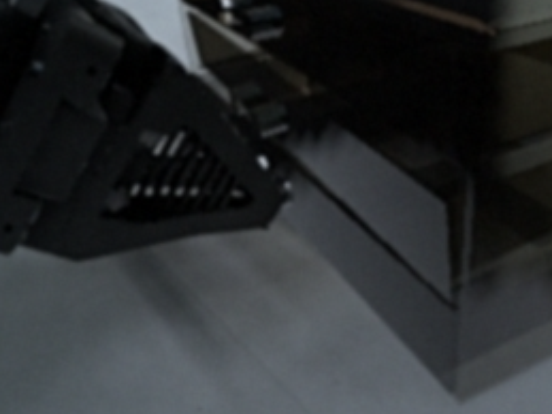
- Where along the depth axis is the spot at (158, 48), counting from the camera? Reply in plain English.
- From the lens, the spot at (158, 48) is about 17.4 centimetres away.
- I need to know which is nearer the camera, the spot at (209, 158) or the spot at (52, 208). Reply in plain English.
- Of the spot at (52, 208) and the spot at (209, 158), the one nearer the lens is the spot at (52, 208).
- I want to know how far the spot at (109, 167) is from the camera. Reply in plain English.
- Along the camera's viewing axis, the spot at (109, 167) is 17.1 centimetres out.
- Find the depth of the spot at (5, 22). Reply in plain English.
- The camera is separated from the spot at (5, 22) by 16.3 centimetres.
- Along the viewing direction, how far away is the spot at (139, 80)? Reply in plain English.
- Seen from the camera, the spot at (139, 80) lies at a depth of 17.7 centimetres.
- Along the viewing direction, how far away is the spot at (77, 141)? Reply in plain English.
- Looking through the camera, the spot at (77, 141) is about 15.6 centimetres away.
